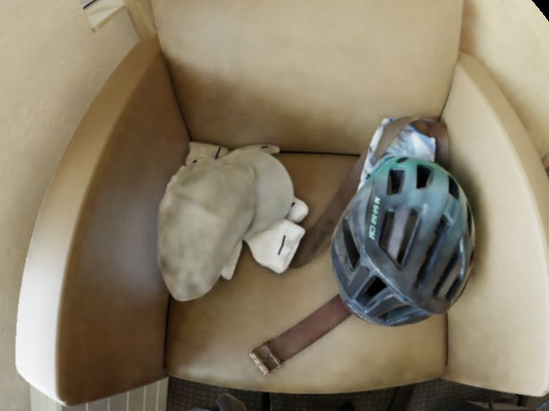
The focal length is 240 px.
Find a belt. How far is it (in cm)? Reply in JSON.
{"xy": [311, 334], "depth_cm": 34.9}
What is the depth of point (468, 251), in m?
0.238
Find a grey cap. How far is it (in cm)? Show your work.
Pixel: (206, 200)
Opposite edges: (179, 181), (238, 242)
Size in the image = √((238 - 179)² + (242 - 181)²) = 85 px
Real size ≈ 12.9 cm
Depth = focal length · real size / size in the image = 240 · 12.9 / 85 = 36.4 cm
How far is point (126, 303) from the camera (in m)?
0.288
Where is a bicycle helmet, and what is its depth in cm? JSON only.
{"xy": [456, 233], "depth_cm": 23.4}
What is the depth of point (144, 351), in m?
0.320
